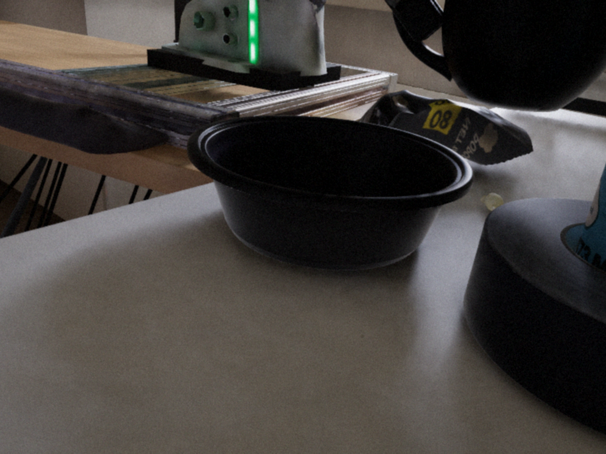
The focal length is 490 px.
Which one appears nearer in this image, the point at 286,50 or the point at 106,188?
the point at 286,50

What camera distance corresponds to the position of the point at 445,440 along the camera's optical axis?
17.6 cm

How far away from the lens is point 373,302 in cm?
25.7

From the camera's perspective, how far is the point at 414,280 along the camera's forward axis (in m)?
0.281

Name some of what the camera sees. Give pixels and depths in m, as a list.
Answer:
- black bowl (318, 183): 0.399 m

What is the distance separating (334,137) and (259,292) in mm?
180

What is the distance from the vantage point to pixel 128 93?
489mm

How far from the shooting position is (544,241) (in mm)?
228

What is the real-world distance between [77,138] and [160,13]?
4.278 feet

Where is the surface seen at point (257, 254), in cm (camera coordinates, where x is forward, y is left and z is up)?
(29.6, 2.7, -1.6)

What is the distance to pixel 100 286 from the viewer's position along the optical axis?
253 millimetres

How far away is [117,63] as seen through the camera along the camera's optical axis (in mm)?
891

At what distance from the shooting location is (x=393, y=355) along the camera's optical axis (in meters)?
0.219

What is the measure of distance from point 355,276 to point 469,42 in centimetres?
14.8

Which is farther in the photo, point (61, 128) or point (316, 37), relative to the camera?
point (316, 37)

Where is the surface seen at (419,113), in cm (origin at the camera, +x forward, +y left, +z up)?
(45.5, -11.0, 10.6)

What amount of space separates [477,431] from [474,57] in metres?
0.200

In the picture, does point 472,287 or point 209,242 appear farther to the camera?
point 209,242
